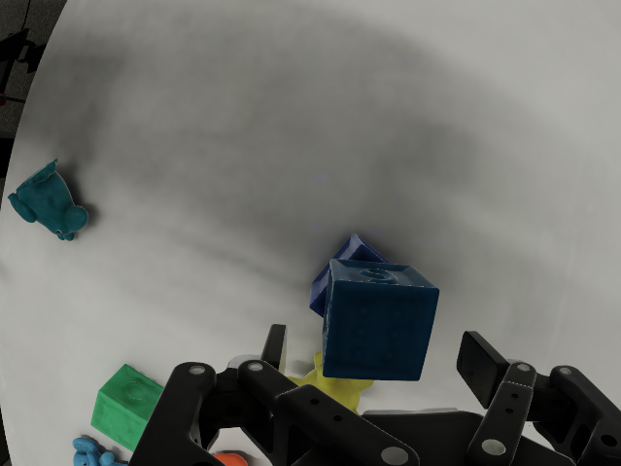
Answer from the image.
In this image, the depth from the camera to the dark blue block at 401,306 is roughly 16.6 cm.
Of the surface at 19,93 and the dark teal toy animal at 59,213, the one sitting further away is the surface at 19,93.
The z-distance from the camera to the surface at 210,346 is 28.5 cm.
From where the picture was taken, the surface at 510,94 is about 24.6 cm away.
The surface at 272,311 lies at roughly 27.8 cm from the camera.
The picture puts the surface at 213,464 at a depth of 6.1 cm.
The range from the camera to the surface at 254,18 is 24.3 cm.
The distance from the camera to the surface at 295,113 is 25.5 cm.
